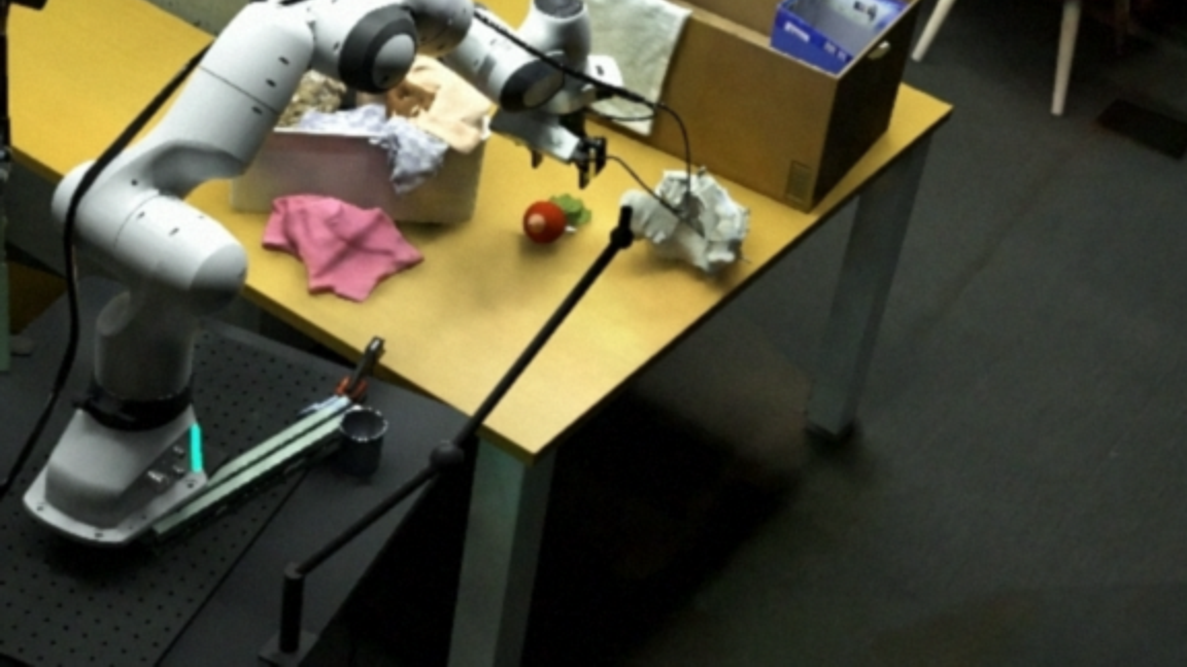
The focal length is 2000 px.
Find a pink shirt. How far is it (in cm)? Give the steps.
Location: (326, 233)
Edge pixels: (264, 234), (414, 266)
Size in pixels = √((414 - 264)² + (266 - 234)²) = 153 px
Real size ≈ 22.3 cm
Distance from the camera = focal length × real size / size in pixels = 2000 × 22.3 / 153 = 291.5 cm
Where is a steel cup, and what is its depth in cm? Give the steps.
Location: (369, 431)
Edge pixels: (361, 407), (361, 477)
Size in pixels = 477 - 407 = 70 px
Real size ≈ 8.8 cm
Distance from the camera = focal length × real size / size in pixels = 2000 × 8.8 / 70 = 251.4 cm
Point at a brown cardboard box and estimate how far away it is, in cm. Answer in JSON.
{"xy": [829, 128], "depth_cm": 312.5}
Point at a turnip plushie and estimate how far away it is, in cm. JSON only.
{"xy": [540, 215], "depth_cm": 299.9}
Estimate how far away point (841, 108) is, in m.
3.143
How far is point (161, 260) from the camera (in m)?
2.185
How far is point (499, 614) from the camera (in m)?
2.842
